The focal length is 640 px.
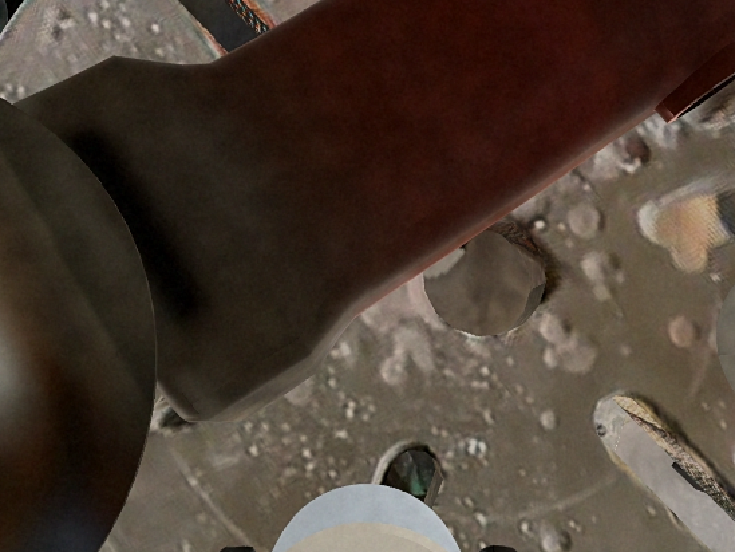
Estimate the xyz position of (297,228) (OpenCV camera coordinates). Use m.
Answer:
(-0.011, -0.007, 0.099)

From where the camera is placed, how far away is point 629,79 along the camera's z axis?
0.367 ft

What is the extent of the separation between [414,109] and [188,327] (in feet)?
0.160

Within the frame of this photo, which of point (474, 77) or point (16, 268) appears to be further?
point (474, 77)

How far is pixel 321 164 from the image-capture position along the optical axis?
3.99 inches

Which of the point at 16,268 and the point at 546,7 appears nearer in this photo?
the point at 16,268

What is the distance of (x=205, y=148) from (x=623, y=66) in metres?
0.071

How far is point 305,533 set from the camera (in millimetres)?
86

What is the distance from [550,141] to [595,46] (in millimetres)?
17

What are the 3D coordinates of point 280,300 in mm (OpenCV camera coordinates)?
(-13, 4, 94)

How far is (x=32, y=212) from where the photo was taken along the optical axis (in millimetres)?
84

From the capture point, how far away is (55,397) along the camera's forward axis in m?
0.079

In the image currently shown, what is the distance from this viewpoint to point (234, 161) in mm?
100

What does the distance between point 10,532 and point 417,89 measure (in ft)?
0.274

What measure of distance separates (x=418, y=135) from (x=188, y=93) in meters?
0.037

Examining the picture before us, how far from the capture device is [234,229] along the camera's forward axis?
0.095m

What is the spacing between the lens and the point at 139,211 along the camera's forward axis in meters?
0.095

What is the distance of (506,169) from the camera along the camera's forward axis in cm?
10.9

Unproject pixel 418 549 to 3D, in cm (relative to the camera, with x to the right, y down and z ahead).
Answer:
(0.7, 3.5, 8.3)

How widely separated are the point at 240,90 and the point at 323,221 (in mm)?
25
